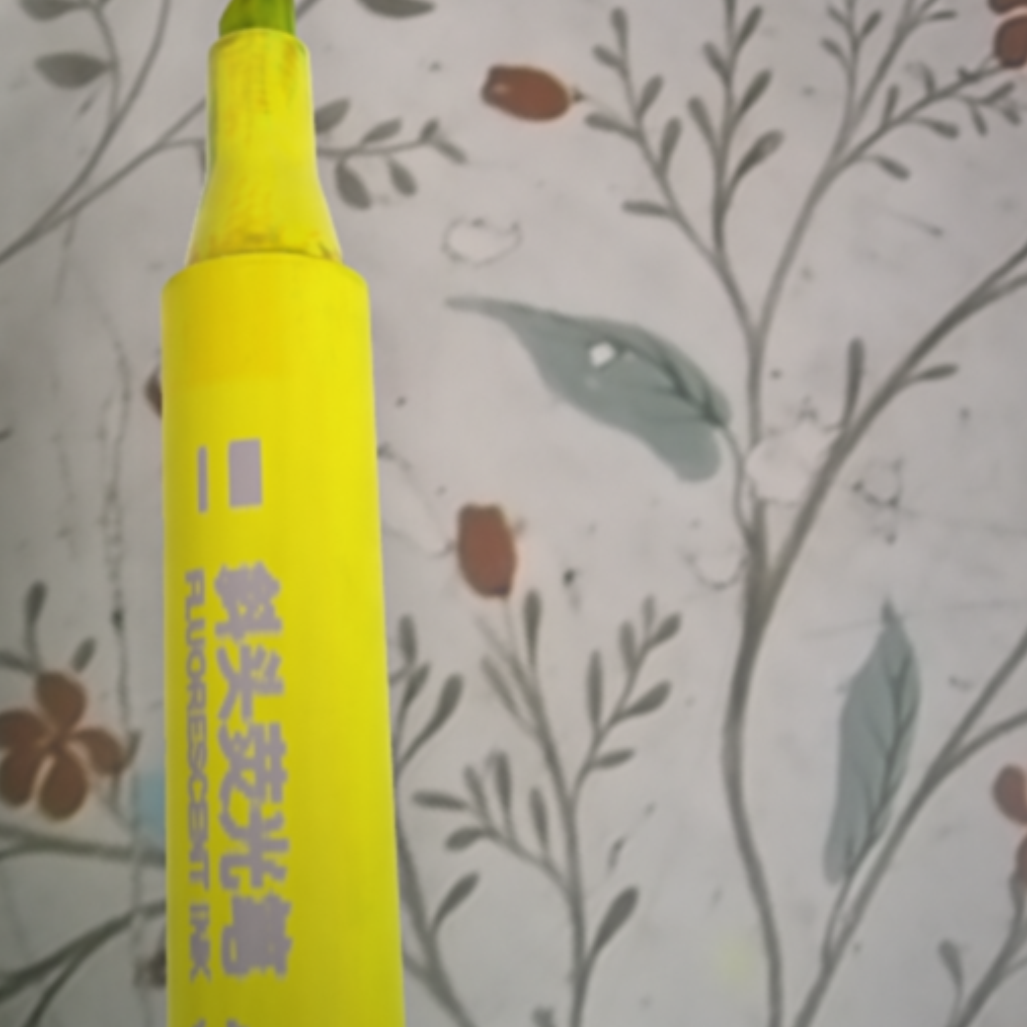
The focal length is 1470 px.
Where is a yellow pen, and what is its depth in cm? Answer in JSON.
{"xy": [310, 938], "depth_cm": 8.8}
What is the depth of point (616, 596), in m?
0.15
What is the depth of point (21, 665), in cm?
14.0
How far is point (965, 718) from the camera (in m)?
0.15
